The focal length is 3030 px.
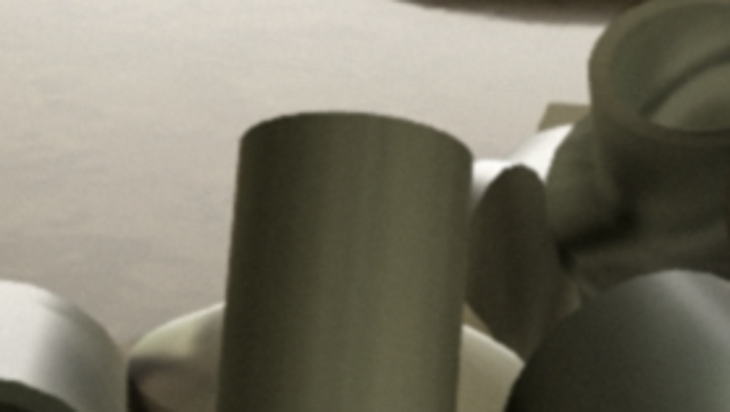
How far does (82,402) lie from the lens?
14.34 inches

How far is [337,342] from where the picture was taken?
30.6 centimetres

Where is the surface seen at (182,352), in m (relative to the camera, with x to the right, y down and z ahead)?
(-0.021, 0.017, 0.352)

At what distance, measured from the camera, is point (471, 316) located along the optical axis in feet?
1.340

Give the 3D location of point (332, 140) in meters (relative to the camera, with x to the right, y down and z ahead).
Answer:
(-0.003, -0.007, 0.313)

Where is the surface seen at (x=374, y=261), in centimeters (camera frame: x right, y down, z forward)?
(0.1, 0.6, 30.9)

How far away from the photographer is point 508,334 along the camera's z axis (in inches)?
17.07

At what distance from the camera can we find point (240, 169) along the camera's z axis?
32.1 centimetres

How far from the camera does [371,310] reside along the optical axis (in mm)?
307

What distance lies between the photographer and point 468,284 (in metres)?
0.429

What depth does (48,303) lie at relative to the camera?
0.388 meters

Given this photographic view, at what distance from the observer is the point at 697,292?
327 mm
